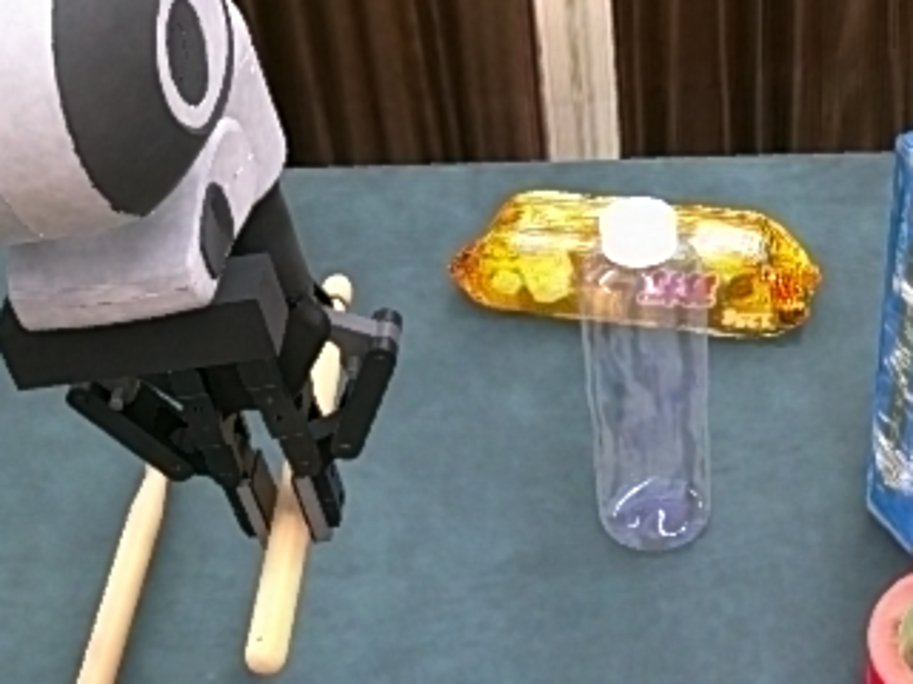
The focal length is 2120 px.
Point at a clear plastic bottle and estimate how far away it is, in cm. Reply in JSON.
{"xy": [669, 454], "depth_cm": 97.8}
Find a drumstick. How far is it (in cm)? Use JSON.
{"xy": [289, 520], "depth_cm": 84.0}
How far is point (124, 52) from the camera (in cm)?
58.6
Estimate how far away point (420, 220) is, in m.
1.24
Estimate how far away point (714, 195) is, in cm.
125.2
